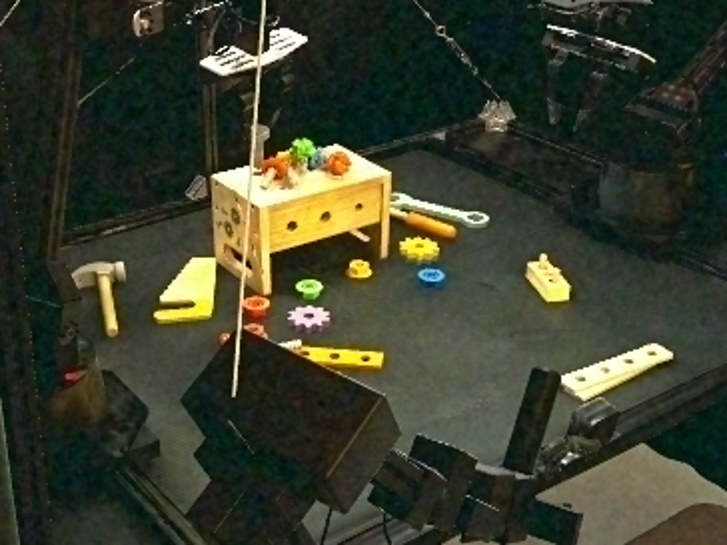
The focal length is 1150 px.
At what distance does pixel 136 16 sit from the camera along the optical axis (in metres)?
1.070

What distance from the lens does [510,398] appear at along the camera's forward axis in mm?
1288

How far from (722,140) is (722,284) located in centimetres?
32.1

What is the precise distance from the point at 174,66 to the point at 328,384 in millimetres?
1129

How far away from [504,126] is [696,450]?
0.638m

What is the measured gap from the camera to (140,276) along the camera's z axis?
1514 millimetres

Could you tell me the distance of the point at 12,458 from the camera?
76.1 cm

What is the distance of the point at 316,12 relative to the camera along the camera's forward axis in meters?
1.737

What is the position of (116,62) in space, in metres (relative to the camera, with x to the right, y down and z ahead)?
(-0.340, -0.289, 1.550)

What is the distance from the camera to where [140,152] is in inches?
64.20

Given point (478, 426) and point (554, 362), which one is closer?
point (478, 426)

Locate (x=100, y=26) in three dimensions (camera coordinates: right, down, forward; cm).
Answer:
(-24.1, -22.6, 103.2)

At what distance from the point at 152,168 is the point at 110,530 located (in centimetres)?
71.2

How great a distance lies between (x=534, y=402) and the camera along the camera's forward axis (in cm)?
88.6

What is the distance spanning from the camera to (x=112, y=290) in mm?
1477

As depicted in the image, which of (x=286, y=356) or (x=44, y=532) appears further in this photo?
(x=44, y=532)

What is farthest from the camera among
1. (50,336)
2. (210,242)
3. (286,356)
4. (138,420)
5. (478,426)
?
(210,242)

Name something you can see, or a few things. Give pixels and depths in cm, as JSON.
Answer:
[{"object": "grey wrench", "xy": [426, 208], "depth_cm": 171.3}, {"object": "toy saw", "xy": [186, 284], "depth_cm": 148.5}, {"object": "toy strip", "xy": [350, 362], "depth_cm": 133.0}, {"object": "toy hammer", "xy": [104, 278], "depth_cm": 146.4}, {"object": "wooden strip", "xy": [570, 380], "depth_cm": 130.4}]
